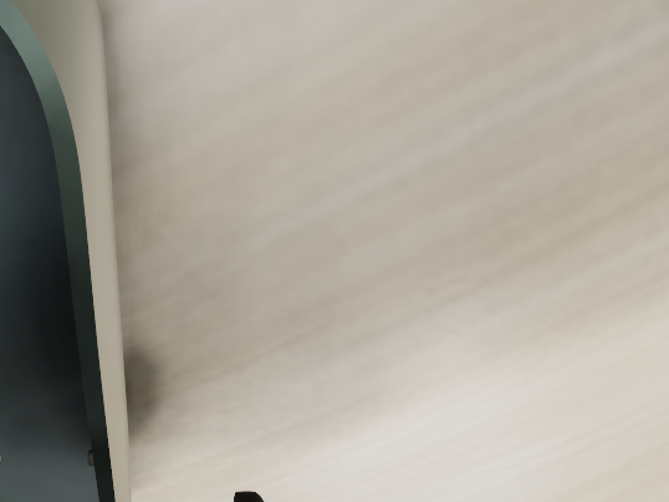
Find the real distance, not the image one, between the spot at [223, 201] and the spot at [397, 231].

1.1 in.

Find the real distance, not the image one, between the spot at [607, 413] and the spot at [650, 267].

1.5 in.

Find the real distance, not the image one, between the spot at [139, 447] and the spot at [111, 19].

3.2 in.

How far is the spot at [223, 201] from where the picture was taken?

4.4 in.

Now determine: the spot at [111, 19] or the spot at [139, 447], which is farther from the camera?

The spot at [139, 447].

